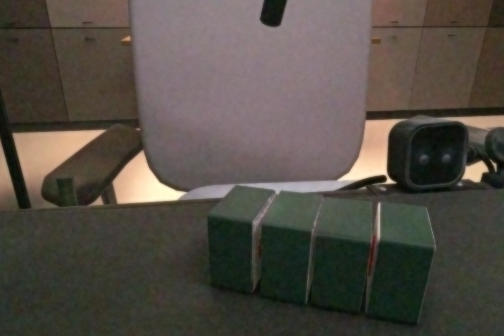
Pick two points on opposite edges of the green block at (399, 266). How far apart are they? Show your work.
True span ≈ 5.0 cm
Edges: (391, 320), (410, 205)
Span in pixels = √((410 - 391)² + (320 - 205)²) = 117 px
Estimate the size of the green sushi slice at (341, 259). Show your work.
True span ≈ 4.9 cm
Edges: (336, 308), (348, 199)
Span in pixels = √((348 - 336)² + (308 - 199)²) = 110 px
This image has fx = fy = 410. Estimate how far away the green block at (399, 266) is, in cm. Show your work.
Distance = focal length × true span / span in pixels = 410 × 5.0 / 117 = 17.5 cm
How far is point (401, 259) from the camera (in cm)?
15.5
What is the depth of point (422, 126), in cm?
27.0
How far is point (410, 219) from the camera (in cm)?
16.8
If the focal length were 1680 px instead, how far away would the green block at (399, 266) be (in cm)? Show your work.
Distance = focal length × true span / span in pixels = 1680 × 5.0 / 117 = 71.8 cm
